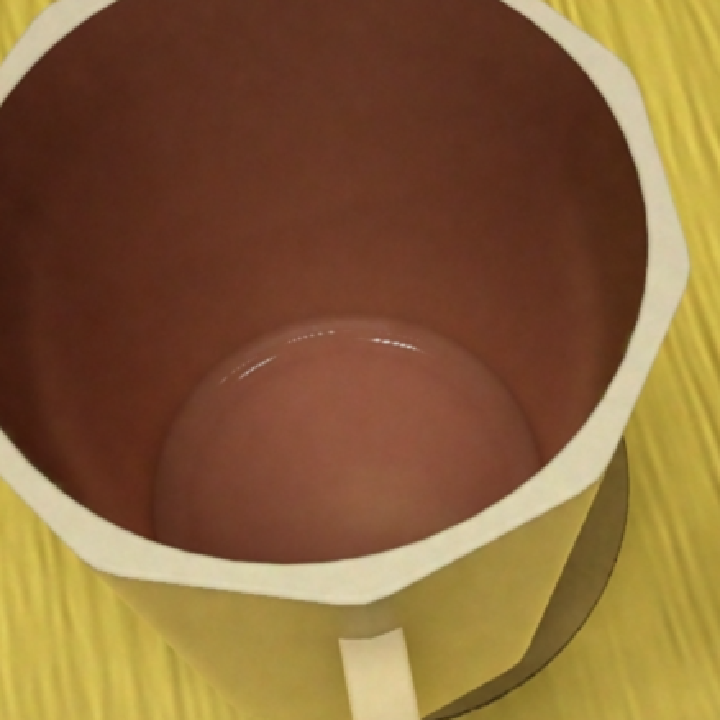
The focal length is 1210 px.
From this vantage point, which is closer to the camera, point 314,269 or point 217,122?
point 217,122

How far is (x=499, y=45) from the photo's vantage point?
147 millimetres

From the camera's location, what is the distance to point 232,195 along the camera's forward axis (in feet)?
0.613

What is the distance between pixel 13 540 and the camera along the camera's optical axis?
0.808 feet

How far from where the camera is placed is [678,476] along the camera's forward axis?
9.60 inches

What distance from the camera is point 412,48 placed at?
0.157 metres

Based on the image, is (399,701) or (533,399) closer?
(399,701)

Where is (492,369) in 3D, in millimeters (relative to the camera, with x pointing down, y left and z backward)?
(2, -24, -223)

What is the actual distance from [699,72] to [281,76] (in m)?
0.151

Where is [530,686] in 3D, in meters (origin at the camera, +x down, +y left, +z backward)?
(0.062, -0.033, -0.229)

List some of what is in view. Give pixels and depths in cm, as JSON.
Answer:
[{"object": "tan cup", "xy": [442, 230], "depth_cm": 19.4}]

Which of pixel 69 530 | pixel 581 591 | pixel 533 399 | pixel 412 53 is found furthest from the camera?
pixel 581 591

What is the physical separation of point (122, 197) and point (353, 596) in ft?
0.259

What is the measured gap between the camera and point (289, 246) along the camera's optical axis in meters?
0.205

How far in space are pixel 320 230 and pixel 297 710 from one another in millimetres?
78

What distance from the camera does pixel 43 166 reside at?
0.150 m

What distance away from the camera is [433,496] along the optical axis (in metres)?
0.219

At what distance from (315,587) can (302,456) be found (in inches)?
4.33
